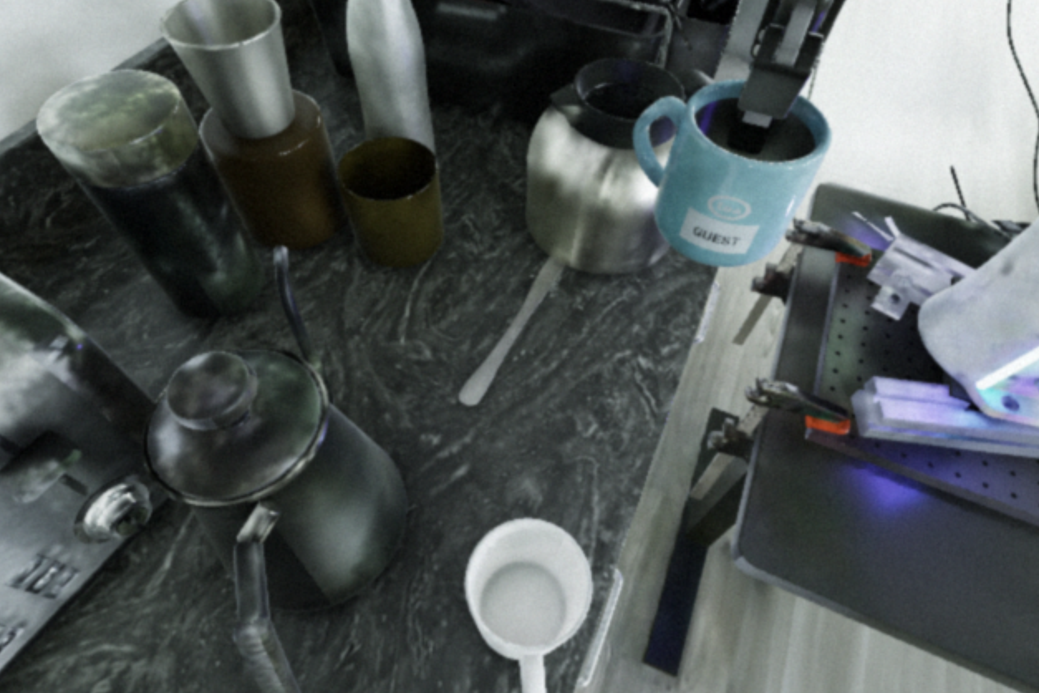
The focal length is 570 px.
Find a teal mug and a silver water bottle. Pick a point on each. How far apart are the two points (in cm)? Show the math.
Teal mug: pixel (738, 188), depth ≈ 31.5 cm
Silver water bottle: pixel (383, 7), depth ≈ 46.9 cm
Difference across the image ≈ 30.2 cm
Depth difference = 46.9 − 31.5 = 15.4 cm
Total distance = √(difference across the image² + depth difference²) = √(30.2² + 15.4²) = 33.9 cm
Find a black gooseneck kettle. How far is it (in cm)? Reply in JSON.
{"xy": [322, 537], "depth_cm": 33.6}
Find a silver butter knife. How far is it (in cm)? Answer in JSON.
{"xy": [542, 282], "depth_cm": 55.9}
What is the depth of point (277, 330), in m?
0.522
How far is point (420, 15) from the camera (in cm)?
62.9
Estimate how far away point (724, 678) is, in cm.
115.7
